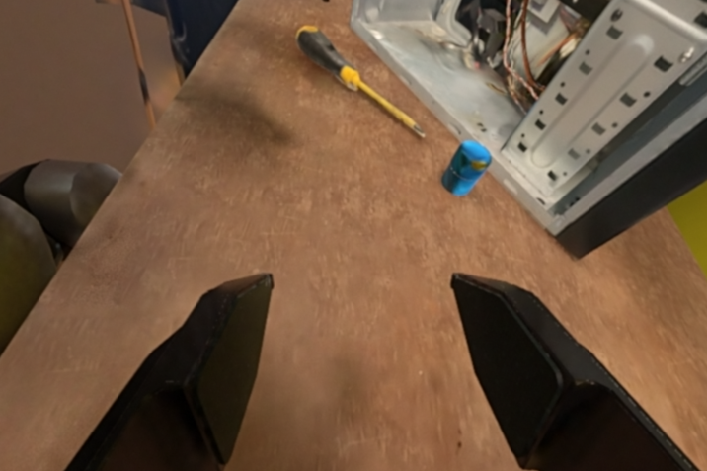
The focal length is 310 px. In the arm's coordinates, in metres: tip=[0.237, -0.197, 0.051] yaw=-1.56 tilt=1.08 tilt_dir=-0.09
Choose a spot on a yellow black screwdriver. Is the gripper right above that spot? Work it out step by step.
Yellow black screwdriver: pixel (320, 48)
Spot straight below the gripper: (322, 360)
Offset right in the image ≈ -0.016 m
Offset up in the image ≈ 0.343 m
Image right, in the arm's axes = (cos(yaw), sin(yaw)) = (cos(-1.56), sin(-1.56)) = (0.011, -1.000)
Image up, in the arm's axes = (-sin(yaw), cos(yaw)) = (1.000, 0.011)
Move = offset right × image right + offset up × image up = -0.016 × (0.011, -1.000) + 0.343 × (1.000, 0.011) = (0.343, 0.020) m
New position = tip + move = (0.237, -0.197) + (0.343, 0.020) = (0.580, -0.177) m
Length of the move = √(0.343² + 0.020²) = 0.344 m
Lined up (within 0.02 m)? 0.344 ≥ 0.02, so no
